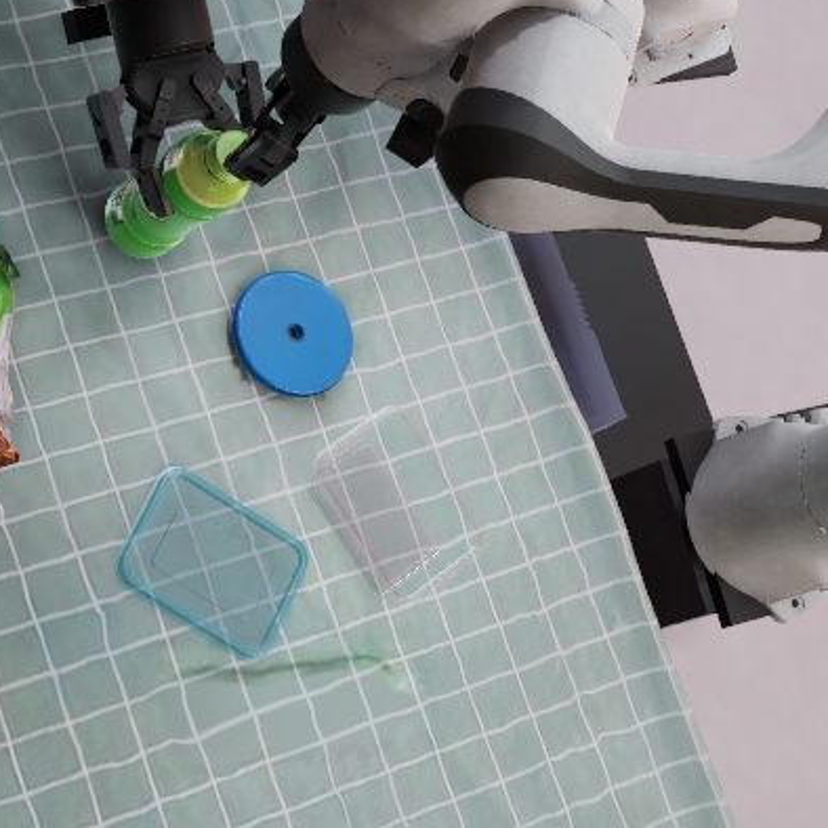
Do you know how wide the clear plastic container seen at column 419, row 526 is?
1. 0.05 m
2. 0.11 m
3. 0.08 m
2. 0.11 m
What is the depth value of the clear plastic container seen at column 419, row 526?
1. 1.13 m
2. 0.44 m
3. 1.79 m
4. 0.71 m
3. 1.79 m
